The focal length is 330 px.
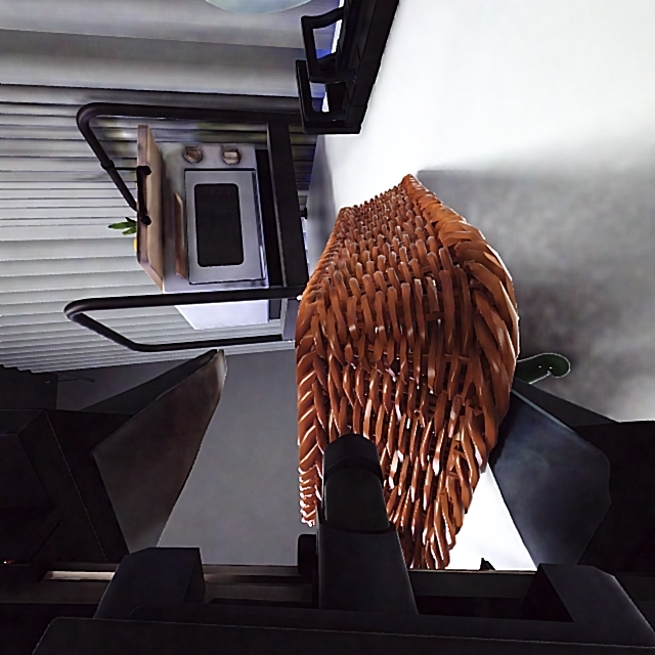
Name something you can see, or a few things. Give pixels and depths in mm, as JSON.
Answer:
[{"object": "black shelf", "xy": [295, 256], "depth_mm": 577}, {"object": "cutting board", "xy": [153, 209], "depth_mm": 578}, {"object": "black dish rack", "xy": [339, 68], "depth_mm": 447}]

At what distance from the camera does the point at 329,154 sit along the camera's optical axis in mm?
644

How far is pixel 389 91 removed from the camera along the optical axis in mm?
353

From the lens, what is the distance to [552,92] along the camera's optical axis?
0.545 feet

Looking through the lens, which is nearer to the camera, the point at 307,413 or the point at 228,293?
the point at 307,413

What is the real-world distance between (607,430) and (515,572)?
33mm

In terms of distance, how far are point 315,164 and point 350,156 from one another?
1.014ft

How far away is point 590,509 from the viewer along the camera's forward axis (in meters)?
0.07

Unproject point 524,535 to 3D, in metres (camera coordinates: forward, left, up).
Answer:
(0.090, -0.053, -0.056)

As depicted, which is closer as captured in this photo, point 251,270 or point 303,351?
point 303,351

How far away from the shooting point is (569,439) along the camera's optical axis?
0.244 feet

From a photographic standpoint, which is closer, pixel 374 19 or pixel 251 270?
pixel 374 19

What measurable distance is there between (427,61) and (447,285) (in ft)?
0.90

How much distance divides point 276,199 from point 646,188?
1.809 ft

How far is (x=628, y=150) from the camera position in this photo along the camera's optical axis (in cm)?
13.5

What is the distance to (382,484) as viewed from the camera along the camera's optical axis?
4.9 cm

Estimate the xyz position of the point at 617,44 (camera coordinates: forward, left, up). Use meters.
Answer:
(0.135, -0.118, 0.115)

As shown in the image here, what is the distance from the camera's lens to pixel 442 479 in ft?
0.39
